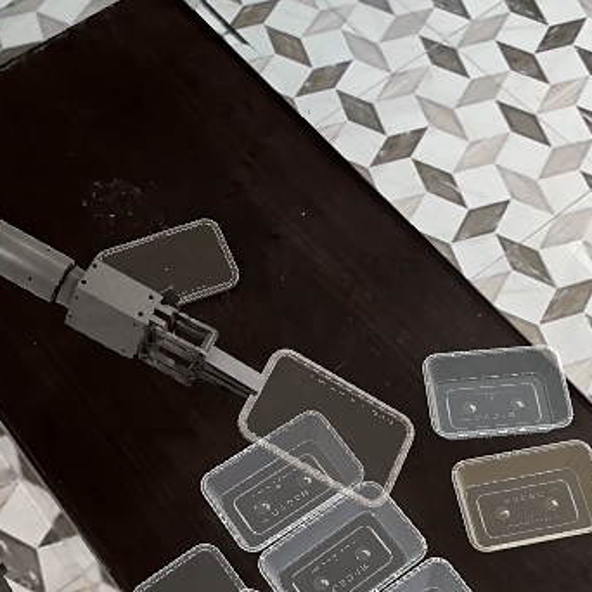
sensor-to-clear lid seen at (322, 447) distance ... 1.40 m
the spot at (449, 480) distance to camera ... 1.63 m
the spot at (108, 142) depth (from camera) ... 1.90 m
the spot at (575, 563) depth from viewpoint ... 1.57 m
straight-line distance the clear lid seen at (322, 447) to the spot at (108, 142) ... 0.69 m
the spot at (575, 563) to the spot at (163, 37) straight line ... 0.98 m
